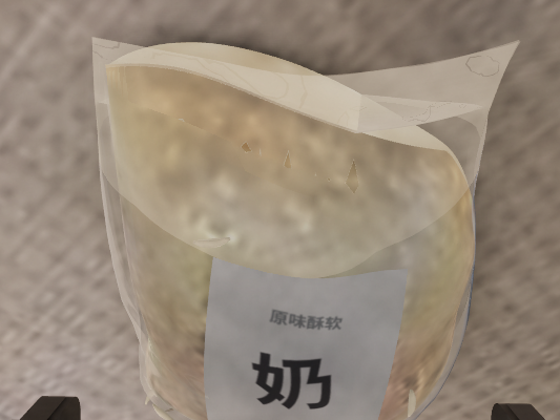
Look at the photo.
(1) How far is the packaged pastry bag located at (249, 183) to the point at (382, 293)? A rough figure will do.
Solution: 4 centimetres
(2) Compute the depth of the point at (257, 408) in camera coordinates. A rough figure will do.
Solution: 17 centimetres
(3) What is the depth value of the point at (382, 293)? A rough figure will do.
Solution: 15 centimetres
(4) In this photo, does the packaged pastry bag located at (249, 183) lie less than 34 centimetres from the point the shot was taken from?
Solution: yes
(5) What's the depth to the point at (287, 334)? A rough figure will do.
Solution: 15 centimetres
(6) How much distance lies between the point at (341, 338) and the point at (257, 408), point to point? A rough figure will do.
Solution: 3 centimetres
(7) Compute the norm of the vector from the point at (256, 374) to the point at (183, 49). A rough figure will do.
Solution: 8 centimetres
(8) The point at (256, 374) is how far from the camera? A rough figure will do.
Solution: 16 centimetres
